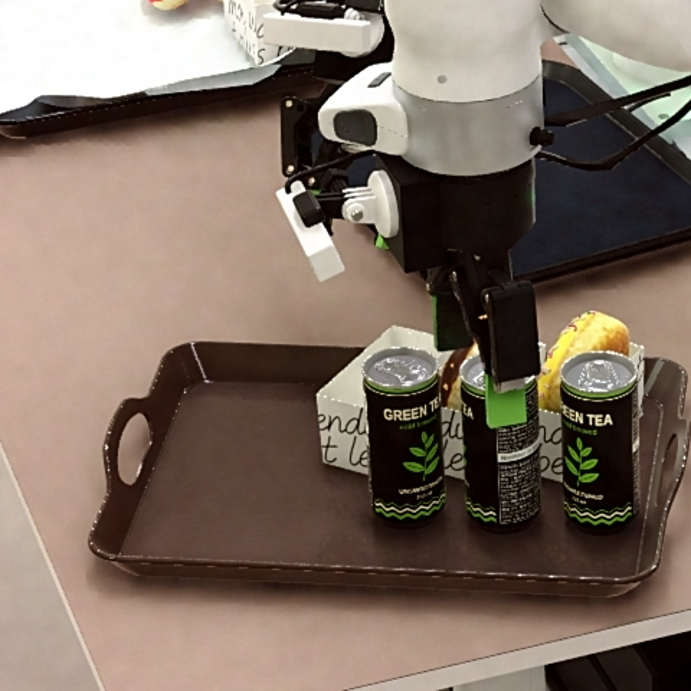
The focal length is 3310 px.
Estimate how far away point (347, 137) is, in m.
1.956
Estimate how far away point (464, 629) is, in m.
2.180
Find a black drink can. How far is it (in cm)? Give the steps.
Pixel: (593, 439)
Edges: (598, 351), (601, 535)
Size in the image = √((601 − 598)² + (535 − 351)²) = 184 px
Real size ≈ 12.6 cm
Distance from the camera = focal length × real size / size in the image = 3310 × 12.6 / 184 = 226.7 cm
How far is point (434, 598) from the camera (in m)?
2.213
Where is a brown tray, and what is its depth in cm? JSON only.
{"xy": [203, 405], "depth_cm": 243.0}
